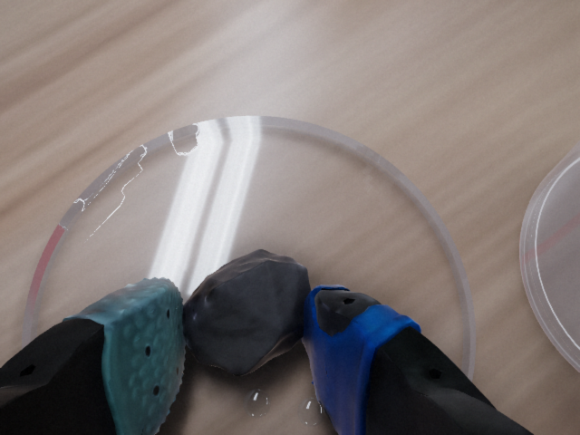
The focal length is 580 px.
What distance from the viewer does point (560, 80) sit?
0.14 metres

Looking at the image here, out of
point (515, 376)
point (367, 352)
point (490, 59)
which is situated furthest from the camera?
point (490, 59)

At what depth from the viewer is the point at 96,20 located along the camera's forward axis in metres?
0.15

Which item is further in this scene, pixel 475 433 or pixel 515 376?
pixel 515 376

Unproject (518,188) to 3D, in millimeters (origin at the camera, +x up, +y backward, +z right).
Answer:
(7, -134, 53)

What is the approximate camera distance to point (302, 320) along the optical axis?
112 mm

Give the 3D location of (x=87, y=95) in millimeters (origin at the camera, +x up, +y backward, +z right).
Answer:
(30, -141, -49)

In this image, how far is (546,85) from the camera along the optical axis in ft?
0.47

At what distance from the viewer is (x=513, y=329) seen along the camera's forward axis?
4.87 inches

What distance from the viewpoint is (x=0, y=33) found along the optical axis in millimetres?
147

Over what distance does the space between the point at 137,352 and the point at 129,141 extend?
0.06 m

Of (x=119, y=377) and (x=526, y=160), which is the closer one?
(x=119, y=377)

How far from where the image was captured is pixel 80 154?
0.14 meters

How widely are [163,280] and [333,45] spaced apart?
0.08 meters

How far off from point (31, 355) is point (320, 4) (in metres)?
0.11

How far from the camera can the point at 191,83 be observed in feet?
0.47

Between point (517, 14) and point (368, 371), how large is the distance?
0.11 m
